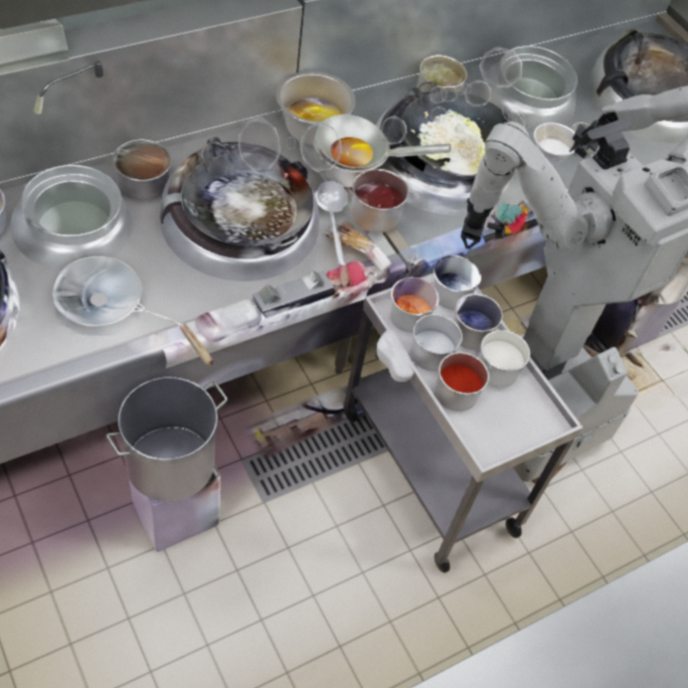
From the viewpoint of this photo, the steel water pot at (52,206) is 342 centimetres away.
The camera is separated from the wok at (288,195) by 344 centimetres.
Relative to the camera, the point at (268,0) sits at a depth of 345 centimetres.
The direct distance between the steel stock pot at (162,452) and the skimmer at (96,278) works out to 62 centimetres.
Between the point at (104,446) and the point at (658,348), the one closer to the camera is the point at (104,446).
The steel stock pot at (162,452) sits 333 centimetres from the camera.
